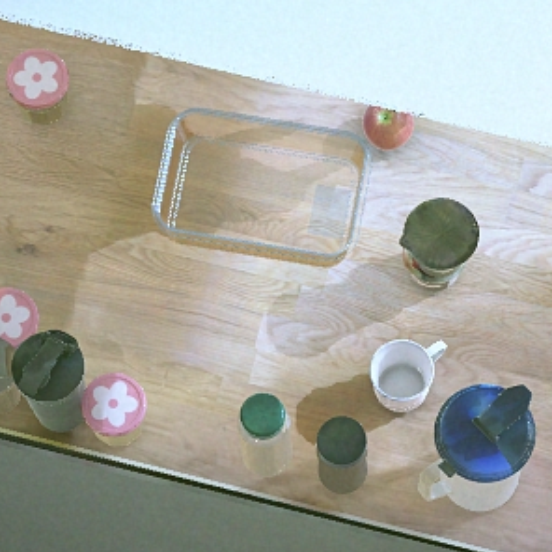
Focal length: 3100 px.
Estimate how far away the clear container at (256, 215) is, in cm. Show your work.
Physical span ≈ 28.2 cm
Opposite edges: (158, 170), (365, 204)
Span in pixels = √((365 - 158)² + (204 - 170)²) = 210 px
Depth = focal length × physical span / span in pixels = 3100 × 28.2 / 210 = 416.3 cm
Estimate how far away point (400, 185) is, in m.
4.237
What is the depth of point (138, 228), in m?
4.226
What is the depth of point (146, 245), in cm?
421.8
